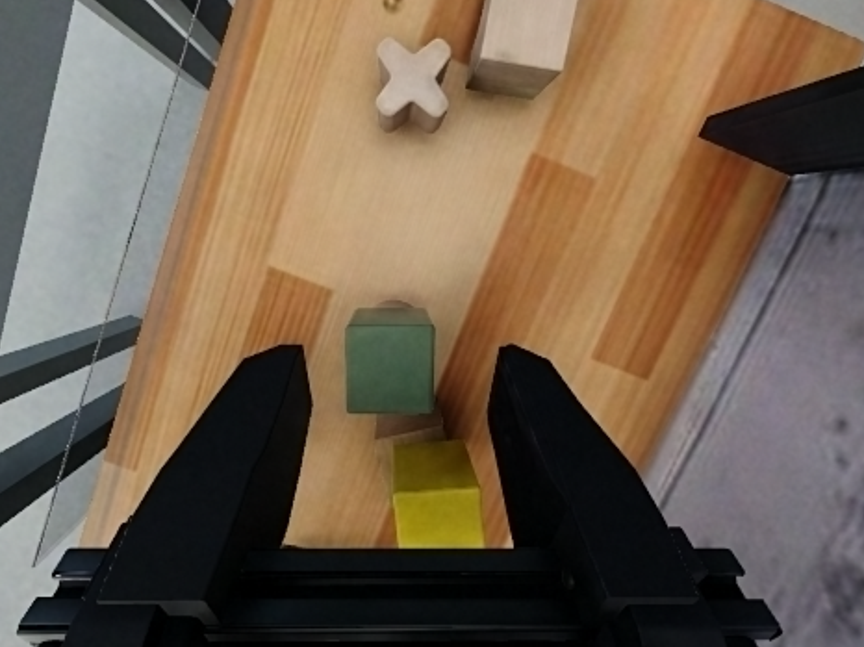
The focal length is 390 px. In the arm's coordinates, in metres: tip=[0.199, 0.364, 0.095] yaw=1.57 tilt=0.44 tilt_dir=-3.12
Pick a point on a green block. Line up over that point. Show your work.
Green block: pixel (381, 340)
Where the gripper would land: (392, 356)
Gap right in the picture ≈ -0.004 m
Gap up in the picture ≈ 0.005 m
Picture right, in the arm's axes = (cos(yaw), sin(yaw)) = (cos(1.57), sin(1.57)) = (0.001, 1.000)
Picture up, in the arm's axes = (-sin(yaw), cos(yaw)) = (-1.000, 0.001)
Move = gap right × picture right + gap up × picture up = -0.004 × (0.001, 1.000) + 0.005 × (-1.000, 0.001) = (-0.005, -0.004) m
Target = tip + move = (0.199, 0.364) + (-0.005, -0.004) = (0.194, 0.360) m
Length of the move = √((-0.005)² + (-0.004)²) = 0.006 m
Already lined up (within 0.02 m)? 0.006 < 0.02, so yes
